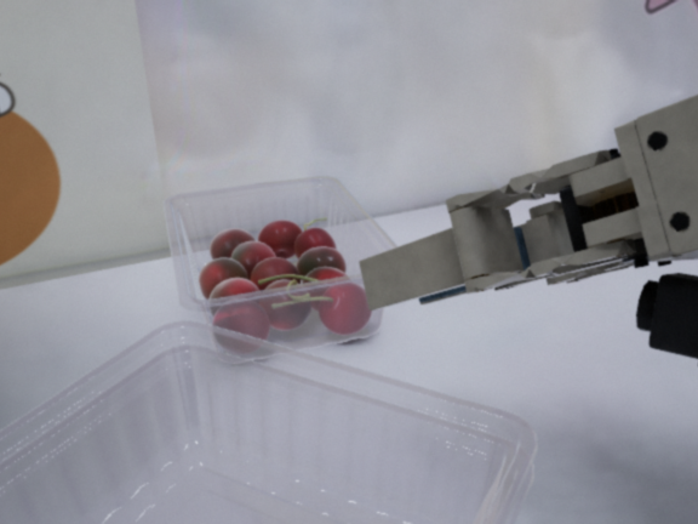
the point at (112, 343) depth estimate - 0.416 metres
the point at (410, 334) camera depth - 0.411 metres
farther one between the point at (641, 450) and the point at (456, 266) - the point at (641, 450)
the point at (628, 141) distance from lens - 0.189 metres
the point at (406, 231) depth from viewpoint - 0.549 metres
